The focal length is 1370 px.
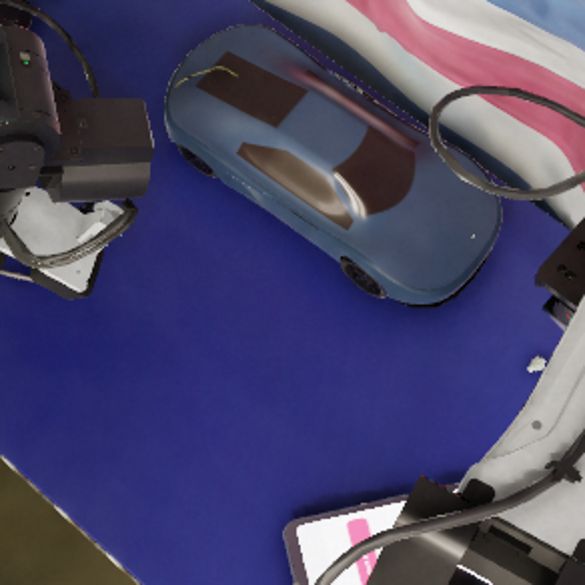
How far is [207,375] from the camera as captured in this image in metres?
1.01

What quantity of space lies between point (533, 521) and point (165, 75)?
651 mm

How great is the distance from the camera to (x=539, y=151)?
1047 millimetres

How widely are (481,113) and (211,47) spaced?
213 mm

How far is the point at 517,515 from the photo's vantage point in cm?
54.5

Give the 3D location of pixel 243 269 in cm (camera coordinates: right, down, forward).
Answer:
(-3.7, -1.7, 104.1)

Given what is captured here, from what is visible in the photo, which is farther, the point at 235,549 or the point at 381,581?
the point at 235,549

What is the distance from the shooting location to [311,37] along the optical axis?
3.843 feet

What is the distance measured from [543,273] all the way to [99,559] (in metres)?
1.04

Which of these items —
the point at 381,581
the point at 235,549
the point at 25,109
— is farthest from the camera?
the point at 235,549

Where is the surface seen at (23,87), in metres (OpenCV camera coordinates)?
(-0.153, -0.117, 0.771)

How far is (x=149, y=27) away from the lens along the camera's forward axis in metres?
1.12

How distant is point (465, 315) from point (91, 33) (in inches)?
15.20

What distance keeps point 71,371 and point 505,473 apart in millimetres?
524

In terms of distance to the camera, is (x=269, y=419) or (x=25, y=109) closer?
(x=25, y=109)

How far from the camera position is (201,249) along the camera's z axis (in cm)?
104.7

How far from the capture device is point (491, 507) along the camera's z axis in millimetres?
537

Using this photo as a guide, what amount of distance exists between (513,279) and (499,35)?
0.18m

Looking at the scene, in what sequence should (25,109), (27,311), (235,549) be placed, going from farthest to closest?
1. (27,311)
2. (235,549)
3. (25,109)

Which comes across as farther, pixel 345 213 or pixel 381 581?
pixel 345 213

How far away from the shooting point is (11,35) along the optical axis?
783 millimetres

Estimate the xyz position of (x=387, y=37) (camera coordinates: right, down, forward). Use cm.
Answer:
(7.4, -19.9, 107.5)

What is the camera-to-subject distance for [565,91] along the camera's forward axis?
982mm
